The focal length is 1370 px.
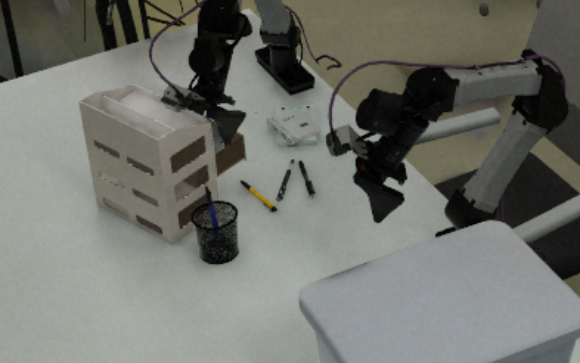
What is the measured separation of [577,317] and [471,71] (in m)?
0.496

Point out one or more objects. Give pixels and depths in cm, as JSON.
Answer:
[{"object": "black mesh pen holder", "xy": [211, 242], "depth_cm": 272.2}]

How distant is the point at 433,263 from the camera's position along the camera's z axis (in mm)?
2332

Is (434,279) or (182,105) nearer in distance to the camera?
(434,279)

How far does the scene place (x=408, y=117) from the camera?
235.6 cm

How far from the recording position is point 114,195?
113.27 inches

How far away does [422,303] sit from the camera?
2.250m

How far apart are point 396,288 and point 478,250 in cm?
17.4

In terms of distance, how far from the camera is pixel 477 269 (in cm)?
231.2

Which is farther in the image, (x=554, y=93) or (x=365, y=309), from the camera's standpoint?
(x=554, y=93)

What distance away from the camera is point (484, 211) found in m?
2.582

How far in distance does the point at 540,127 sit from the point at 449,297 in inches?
17.29

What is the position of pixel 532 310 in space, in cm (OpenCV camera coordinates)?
(39.4, 21.0, 221.8)

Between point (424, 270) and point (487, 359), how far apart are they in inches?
9.31

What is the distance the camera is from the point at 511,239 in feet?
7.786

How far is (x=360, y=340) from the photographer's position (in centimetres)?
219.1

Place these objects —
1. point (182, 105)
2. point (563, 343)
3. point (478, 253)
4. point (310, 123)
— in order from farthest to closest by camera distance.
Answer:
point (310, 123)
point (182, 105)
point (478, 253)
point (563, 343)

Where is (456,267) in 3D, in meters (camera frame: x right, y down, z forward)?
(0.283, 0.147, 2.319)
